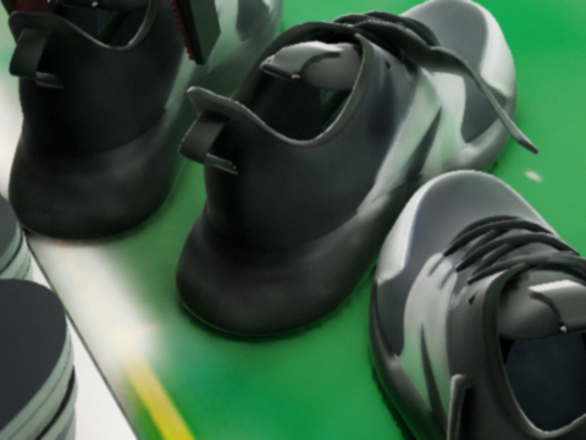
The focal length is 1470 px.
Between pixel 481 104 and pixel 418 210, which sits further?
pixel 481 104

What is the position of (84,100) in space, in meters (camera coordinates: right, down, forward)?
(-0.096, -0.055, 0.679)

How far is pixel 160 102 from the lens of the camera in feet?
2.344

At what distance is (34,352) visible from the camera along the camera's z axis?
49.6 centimetres

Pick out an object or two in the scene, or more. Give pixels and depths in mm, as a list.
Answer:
- black grey sneaker [311,230]: 635 mm

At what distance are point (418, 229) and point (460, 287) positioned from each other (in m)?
0.078

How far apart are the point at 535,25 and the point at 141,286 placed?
296mm

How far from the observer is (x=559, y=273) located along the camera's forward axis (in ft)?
1.740

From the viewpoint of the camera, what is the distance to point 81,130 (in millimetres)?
687

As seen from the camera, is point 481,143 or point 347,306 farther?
point 481,143

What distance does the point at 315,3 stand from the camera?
0.869 meters

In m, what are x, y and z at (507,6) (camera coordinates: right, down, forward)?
(0.125, -0.124, 0.851)

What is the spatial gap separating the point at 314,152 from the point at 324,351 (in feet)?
0.287

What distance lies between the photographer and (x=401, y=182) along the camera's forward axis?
2.214 ft

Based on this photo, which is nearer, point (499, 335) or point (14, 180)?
point (499, 335)

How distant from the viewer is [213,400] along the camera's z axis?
618mm

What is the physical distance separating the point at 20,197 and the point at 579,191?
0.890ft

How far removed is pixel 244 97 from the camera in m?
0.653
